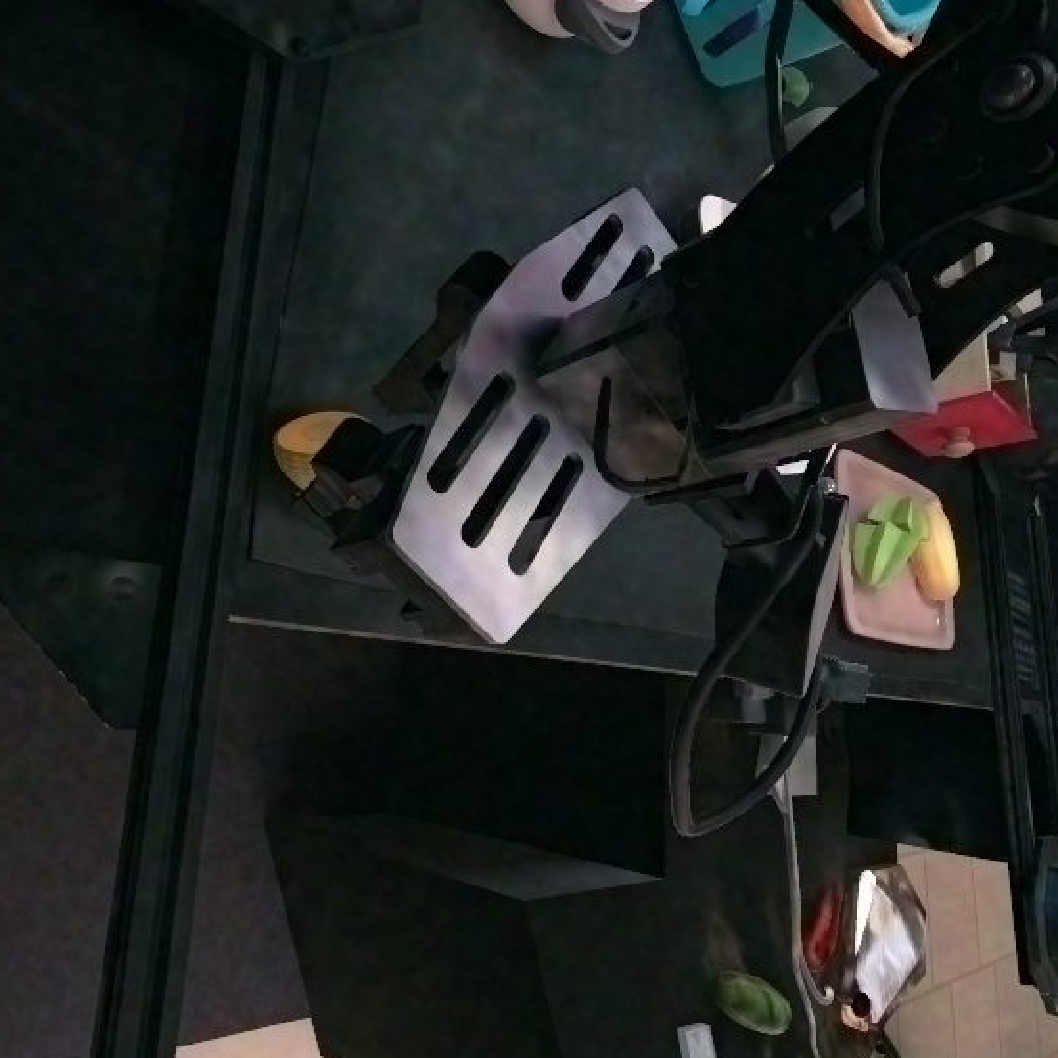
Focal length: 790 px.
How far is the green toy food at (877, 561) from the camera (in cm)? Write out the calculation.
Real size ≈ 5.2 cm
Edge pixels: (869, 586), (891, 523)
Size in pixels = √((891 − 869)² + (586 − 523)²) = 67 px
Distance from the camera = focal length × real size / size in pixels = 790 × 5.2 / 67 = 61.3 cm
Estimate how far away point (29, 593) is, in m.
0.251
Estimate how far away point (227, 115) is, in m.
0.321
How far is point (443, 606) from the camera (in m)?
0.183
